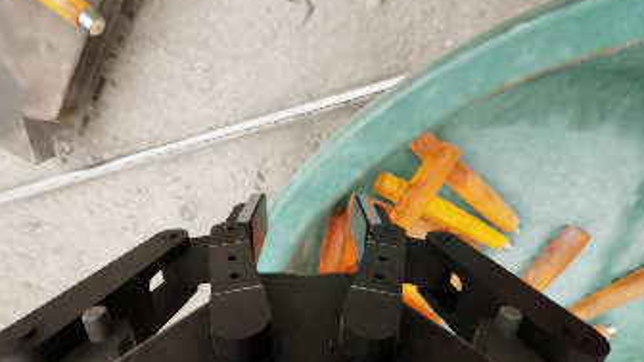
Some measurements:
To aim the arm at the surface at (x=345, y=184), jog it 2.3 centimeters to the right and 0.2 centimeters up.
The distance separating the wooden handle at (x=407, y=213) from the fingertips is 19.1 centimeters.
The wooden rod at (x=334, y=244) lies to the gripper's right.
The distance from the fingertips to the long rod at (x=317, y=104) is 20.4 centimeters.
Measured along the approach axis, the fingertips are short of the wooden rod at (x=334, y=244) by 15.2 centimeters.
